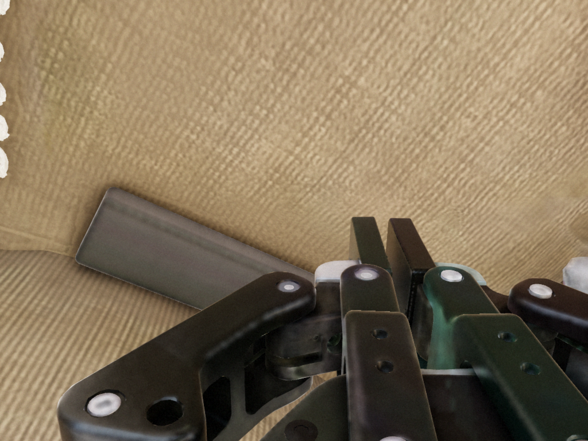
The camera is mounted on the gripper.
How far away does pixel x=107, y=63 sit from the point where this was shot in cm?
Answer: Somewhere near 24.6 cm.
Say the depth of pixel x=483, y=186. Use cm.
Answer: Pixel x=483, y=186 sits about 28.0 cm away.
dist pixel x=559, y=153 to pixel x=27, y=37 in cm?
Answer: About 25.9 cm apart.
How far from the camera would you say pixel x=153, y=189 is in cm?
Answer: Around 29.7 cm.
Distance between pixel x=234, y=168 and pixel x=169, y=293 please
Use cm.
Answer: 9.0 cm or so.
